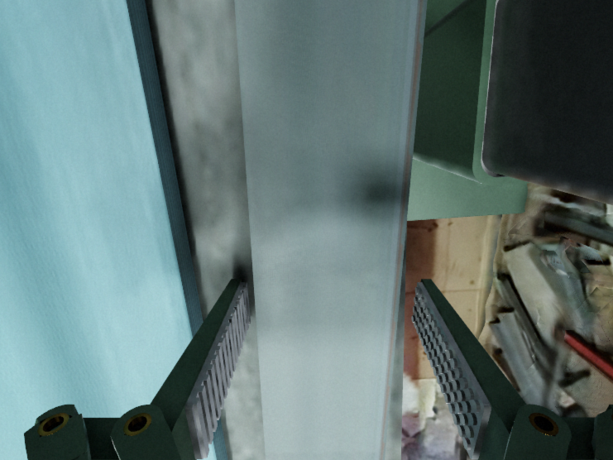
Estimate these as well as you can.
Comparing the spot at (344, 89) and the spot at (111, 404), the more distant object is the spot at (111, 404).
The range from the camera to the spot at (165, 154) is 131 mm.
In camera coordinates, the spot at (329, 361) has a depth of 156 mm.
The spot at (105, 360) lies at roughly 140 mm from the camera.
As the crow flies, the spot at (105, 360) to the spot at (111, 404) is 23 mm.
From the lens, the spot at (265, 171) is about 129 mm away.
